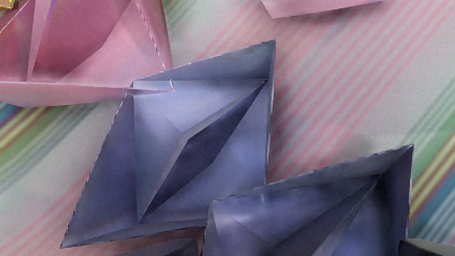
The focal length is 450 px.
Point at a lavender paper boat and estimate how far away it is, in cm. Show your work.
Pixel: (130, 190)
Opposite edges: (149, 75), (190, 228)
Apparent span = √((190 − 149)² + (228 − 75)²) = 158 px
Actual span ≈ 4.4 cm
Distance from the camera = focal length × actual span ÷ apparent span = 450 × 4.4 ÷ 158 = 12.5 cm
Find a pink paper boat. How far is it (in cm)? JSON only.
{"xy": [96, 0], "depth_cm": 12.1}
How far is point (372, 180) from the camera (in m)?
0.100
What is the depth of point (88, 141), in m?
0.124
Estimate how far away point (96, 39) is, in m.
0.126
